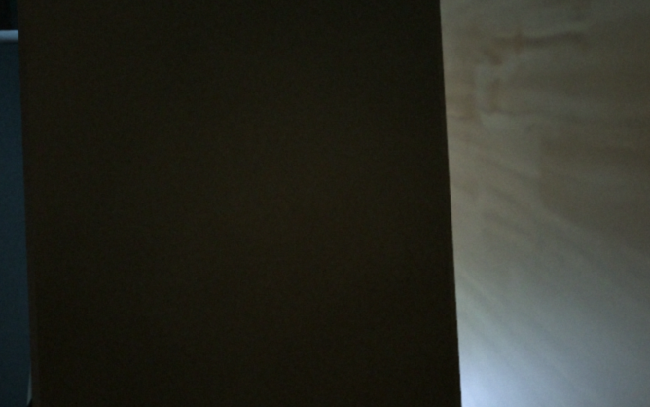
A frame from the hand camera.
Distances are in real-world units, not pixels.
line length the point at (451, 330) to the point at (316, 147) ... 4.6 cm
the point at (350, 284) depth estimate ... 16.2 cm
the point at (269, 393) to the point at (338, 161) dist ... 4.8 cm
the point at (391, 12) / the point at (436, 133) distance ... 2.7 cm
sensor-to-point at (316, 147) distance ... 16.2 cm
